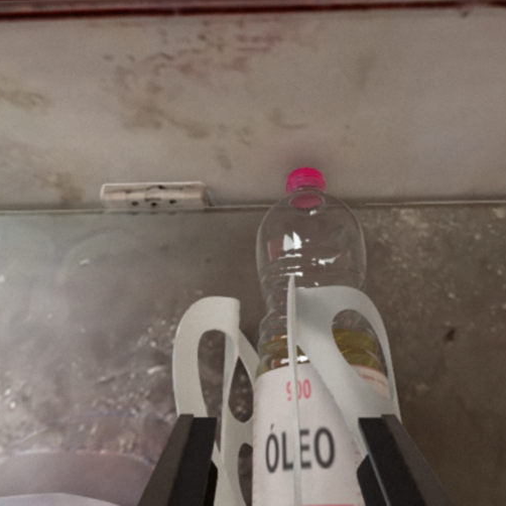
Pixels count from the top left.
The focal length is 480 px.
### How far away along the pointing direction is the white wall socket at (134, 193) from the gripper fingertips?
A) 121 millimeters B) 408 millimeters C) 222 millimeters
C) 222 millimeters

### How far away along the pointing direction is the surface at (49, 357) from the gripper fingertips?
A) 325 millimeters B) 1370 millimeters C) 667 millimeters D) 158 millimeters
D) 158 millimeters

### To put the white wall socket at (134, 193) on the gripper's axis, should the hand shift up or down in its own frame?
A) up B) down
A) up

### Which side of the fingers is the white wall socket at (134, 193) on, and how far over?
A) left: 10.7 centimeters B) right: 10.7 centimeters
A) left: 10.7 centimeters

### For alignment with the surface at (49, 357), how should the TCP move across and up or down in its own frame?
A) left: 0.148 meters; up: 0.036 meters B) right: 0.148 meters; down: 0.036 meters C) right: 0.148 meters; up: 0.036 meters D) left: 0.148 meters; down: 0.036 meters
D) left: 0.148 meters; down: 0.036 meters

